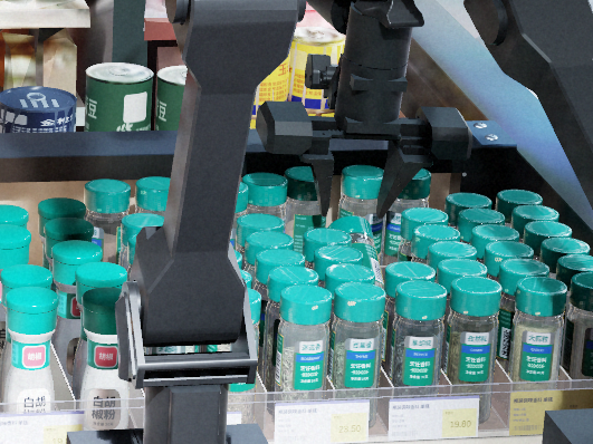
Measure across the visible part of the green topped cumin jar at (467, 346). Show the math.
Real span ≈ 4.2 cm
Endpoints: (445, 345), (496, 349)
Span in the image = √((496 - 445)² + (349 - 345)²) = 51 px
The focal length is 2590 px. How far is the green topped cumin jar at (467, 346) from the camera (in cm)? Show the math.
Distance = focal length · real span / span in the image = 2590 · 4.2 / 51 = 213.3 cm
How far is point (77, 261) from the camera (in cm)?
212.0
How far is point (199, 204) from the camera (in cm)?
169.8
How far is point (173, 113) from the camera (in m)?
2.695
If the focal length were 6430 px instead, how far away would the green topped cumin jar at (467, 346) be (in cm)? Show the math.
Distance = focal length · real span / span in the image = 6430 · 4.2 / 51 = 529.5 cm
